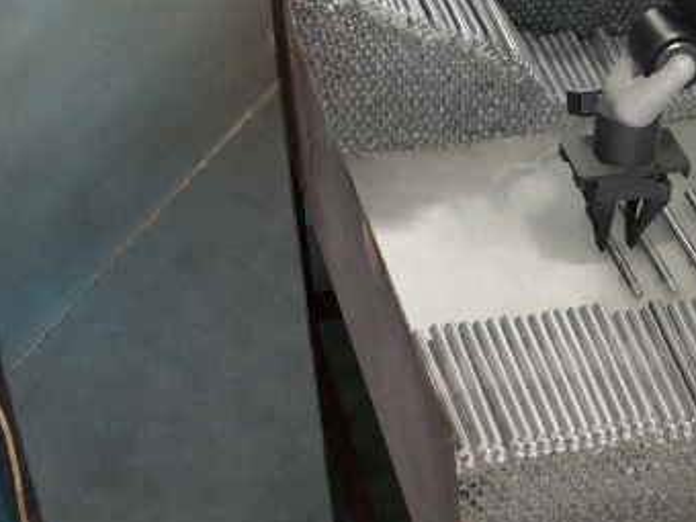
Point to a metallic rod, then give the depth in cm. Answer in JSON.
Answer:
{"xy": [525, 324], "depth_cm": 125.9}

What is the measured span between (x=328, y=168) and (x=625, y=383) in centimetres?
35.6

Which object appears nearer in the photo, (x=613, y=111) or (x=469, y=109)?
(x=613, y=111)

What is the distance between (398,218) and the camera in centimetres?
158.2

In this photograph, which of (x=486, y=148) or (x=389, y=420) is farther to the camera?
(x=486, y=148)

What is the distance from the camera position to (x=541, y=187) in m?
1.620

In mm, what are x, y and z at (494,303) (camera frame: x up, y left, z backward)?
(-38, -128, -1470)

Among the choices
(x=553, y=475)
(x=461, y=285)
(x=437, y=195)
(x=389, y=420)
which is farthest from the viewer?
(x=437, y=195)

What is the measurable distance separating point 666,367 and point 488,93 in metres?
0.501

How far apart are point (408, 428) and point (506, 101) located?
529 millimetres

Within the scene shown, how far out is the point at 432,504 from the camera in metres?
1.185

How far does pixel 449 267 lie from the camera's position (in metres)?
1.517

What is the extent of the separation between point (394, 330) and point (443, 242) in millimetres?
340

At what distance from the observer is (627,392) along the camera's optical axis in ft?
3.945

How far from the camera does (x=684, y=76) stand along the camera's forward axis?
1371mm

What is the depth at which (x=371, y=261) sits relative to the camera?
1273mm

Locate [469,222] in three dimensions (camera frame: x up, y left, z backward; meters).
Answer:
(0.036, -0.114, -1.576)

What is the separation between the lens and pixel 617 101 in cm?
140.8
